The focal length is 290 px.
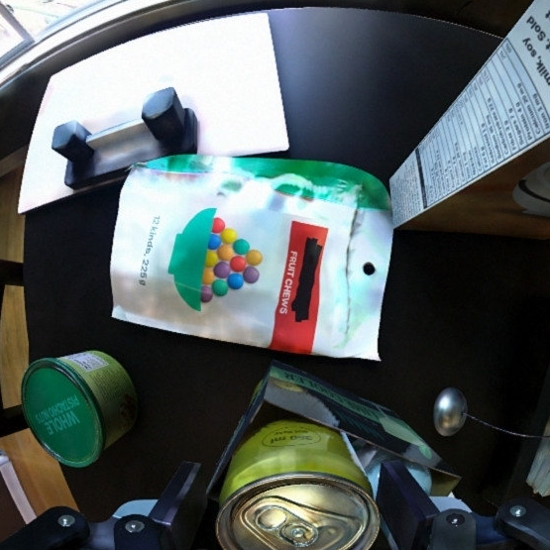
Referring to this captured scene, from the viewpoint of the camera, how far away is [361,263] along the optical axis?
214 millimetres

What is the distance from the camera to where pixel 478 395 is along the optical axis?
0.21 meters

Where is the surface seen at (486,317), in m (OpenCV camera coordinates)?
(0.191, 0.039, 0.214)

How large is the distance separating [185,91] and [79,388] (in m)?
0.27

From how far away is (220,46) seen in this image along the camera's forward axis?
0.786 feet

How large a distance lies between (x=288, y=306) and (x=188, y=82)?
9.24 inches

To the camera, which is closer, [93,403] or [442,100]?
[93,403]

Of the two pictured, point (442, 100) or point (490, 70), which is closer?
point (490, 70)

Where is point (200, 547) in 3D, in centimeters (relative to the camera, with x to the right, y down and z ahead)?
(-2.7, 9.7, 6.9)

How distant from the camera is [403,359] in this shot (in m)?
0.21

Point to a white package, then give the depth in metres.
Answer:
(291, 279), 0.204 metres

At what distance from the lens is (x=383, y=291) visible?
0.703 ft

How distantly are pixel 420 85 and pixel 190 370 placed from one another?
1.170ft

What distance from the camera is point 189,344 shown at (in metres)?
0.22

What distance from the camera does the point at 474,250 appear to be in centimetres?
22.0

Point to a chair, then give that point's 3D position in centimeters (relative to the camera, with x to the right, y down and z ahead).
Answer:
(3, 426), at (-61.1, 33.7, 38.2)

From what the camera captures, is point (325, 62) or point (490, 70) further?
point (325, 62)

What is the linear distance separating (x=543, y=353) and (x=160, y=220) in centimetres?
34.7

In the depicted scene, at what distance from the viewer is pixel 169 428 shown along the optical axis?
0.21 meters

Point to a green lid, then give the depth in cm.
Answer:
(48,395), 15.6 cm
